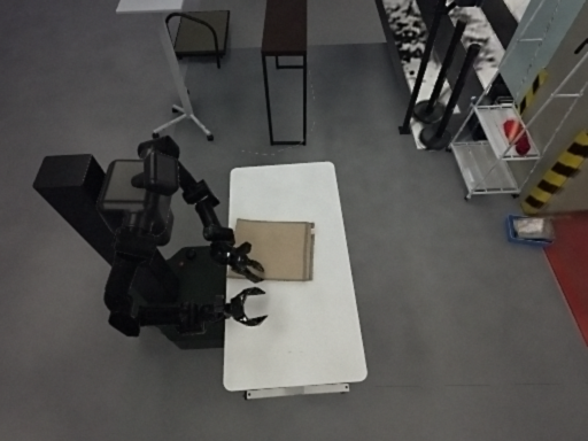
The distance of the blue bin seen at column 510, row 232 from point column 311, row 299 is about 1.82 meters.
The distance of point column 236, row 330 from point column 122, row 342 is about 1.18 meters.
The distance of point column 487, row 275 from point column 107, row 370 is about 2.59 meters.
The distance of point column 308, row 280 from point column 49, row 426 is about 1.78 meters.
Between point column 49, row 426 and the blue bin seen at column 510, row 232, the one more in the foreground is point column 49, row 426.
The scene depth at point column 236, row 330 is 1.68 meters.
